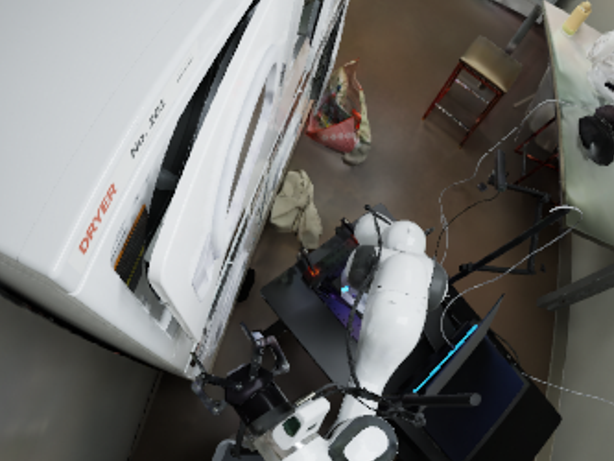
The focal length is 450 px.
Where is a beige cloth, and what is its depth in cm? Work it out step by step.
Pixel: (292, 209)
Opposite edges: (274, 200), (318, 215)
Size in the image = sqrt((318 - 274)^2 + (215 - 200)^2) = 46 px
True size: about 25.9 cm
Distance from the camera = focal length * true size / size in the image = 450 * 25.9 / 46 = 253.4 cm
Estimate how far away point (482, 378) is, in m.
1.384
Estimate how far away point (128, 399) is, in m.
1.409
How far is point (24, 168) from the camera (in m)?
0.277
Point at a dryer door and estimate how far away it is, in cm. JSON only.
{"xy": [218, 201], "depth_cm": 54.6}
